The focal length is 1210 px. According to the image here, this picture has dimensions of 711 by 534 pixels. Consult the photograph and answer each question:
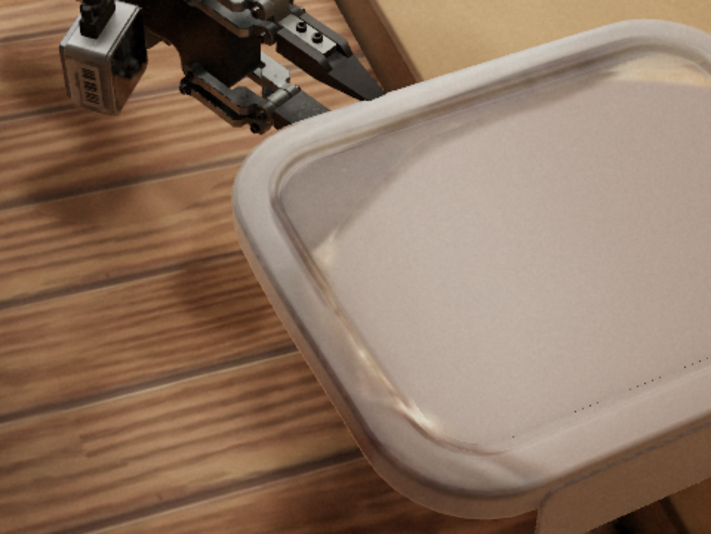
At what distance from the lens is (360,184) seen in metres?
0.523

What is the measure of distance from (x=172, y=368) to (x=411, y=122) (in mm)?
181

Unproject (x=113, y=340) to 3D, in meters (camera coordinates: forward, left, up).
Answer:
(0.626, 0.125, -0.038)

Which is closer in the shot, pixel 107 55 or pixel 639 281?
pixel 639 281

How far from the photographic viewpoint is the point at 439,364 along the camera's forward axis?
1.519 feet

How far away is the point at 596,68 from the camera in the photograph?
577 millimetres

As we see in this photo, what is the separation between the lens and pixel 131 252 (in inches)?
26.12

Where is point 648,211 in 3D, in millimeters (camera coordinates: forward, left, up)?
(519, -124, 24)

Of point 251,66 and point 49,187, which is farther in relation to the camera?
point 49,187

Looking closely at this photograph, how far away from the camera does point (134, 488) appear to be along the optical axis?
57.4cm

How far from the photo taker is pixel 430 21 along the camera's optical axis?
0.750 meters

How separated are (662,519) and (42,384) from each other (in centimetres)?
30.6

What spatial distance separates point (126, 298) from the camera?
644mm

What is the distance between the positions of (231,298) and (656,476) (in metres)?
0.271

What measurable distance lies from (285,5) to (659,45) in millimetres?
181

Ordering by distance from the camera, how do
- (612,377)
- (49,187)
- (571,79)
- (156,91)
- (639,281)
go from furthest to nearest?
(156,91) > (49,187) > (571,79) > (639,281) > (612,377)

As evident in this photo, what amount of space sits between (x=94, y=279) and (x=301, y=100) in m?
0.151

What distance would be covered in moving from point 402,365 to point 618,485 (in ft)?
0.298

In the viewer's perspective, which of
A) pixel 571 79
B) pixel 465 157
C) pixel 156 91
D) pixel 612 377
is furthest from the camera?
pixel 156 91

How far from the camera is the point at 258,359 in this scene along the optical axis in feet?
2.060

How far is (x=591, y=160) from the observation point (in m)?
0.537

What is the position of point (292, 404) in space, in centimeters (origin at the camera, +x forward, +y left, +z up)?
(61.3, 3.2, -6.9)

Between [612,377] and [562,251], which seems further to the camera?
[562,251]
